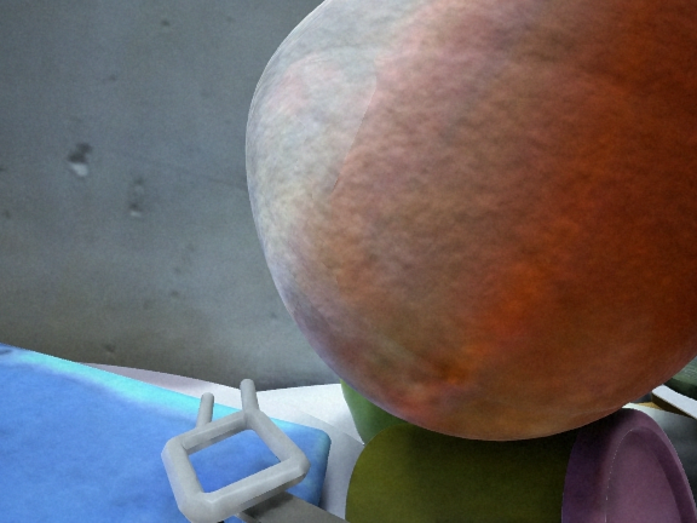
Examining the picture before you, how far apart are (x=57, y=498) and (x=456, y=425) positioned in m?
0.081

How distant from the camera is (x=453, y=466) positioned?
92 millimetres

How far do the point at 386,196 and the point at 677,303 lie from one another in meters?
0.034

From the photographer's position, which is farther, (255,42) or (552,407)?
(255,42)

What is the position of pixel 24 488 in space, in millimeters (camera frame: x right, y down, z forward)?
(-62, 43, 106)

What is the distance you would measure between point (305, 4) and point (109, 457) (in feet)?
0.566

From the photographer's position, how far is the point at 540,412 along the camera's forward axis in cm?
6.8

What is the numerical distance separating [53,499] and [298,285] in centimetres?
7.2

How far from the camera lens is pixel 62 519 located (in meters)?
0.100

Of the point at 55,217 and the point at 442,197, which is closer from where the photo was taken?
the point at 442,197

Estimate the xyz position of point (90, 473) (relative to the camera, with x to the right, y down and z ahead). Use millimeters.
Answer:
(-54, 44, 114)

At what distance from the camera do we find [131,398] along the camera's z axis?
0.483 ft

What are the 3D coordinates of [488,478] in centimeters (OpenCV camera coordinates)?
(2.3, 3.6, 8.6)

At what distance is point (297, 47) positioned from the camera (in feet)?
0.236

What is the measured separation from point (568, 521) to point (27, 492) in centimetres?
9.7

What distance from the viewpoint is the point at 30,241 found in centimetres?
21.2

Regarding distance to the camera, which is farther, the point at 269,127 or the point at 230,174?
the point at 230,174

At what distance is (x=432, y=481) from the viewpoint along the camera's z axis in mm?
92

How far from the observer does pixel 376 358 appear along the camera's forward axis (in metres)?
0.069

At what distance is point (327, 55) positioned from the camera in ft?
0.218

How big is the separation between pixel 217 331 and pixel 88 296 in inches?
2.01
